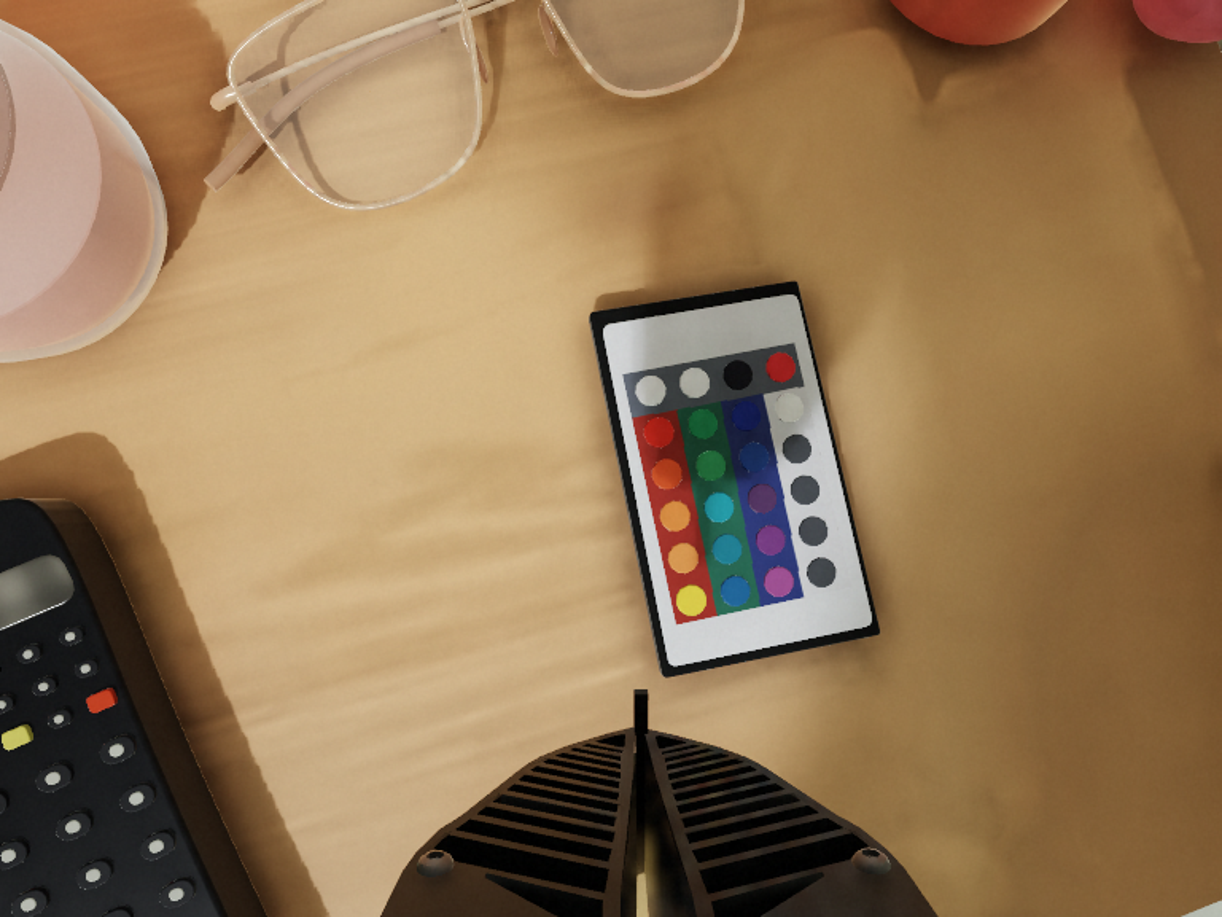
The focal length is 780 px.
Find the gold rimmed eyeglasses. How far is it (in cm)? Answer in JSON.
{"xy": [309, 126], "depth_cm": 18.5}
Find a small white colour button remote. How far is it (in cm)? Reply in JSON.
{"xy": [734, 470], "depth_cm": 19.5}
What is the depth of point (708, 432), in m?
0.194
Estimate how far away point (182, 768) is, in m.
0.177
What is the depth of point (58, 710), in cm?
16.6
